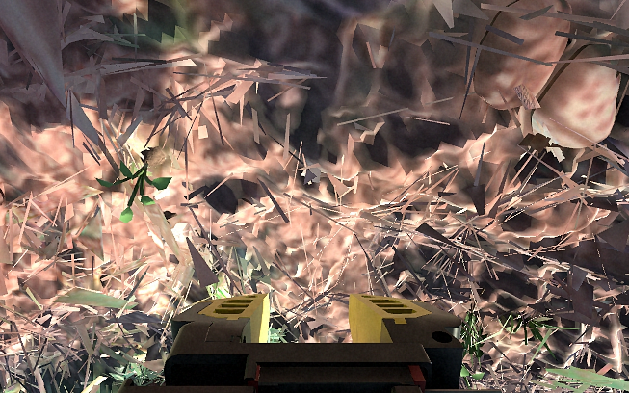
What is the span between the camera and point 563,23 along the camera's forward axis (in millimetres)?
144

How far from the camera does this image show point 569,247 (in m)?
0.243

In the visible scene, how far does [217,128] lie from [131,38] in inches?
2.16

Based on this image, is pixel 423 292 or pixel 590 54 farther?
pixel 423 292

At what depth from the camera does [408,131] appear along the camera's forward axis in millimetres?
183

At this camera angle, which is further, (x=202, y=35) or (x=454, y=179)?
(x=454, y=179)

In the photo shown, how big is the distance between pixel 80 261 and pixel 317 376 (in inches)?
8.48

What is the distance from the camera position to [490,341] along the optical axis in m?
0.330

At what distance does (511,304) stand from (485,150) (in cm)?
14.2

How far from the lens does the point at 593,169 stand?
189 mm

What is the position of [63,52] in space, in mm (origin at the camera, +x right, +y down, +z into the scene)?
(-113, -65, 189)

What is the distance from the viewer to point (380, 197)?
0.722 feet

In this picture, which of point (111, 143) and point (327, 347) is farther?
point (111, 143)

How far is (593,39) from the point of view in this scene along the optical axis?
12.9cm

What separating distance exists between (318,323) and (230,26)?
225 millimetres

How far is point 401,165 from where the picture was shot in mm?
197

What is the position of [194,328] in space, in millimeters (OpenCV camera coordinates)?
(-35, 38, 122)
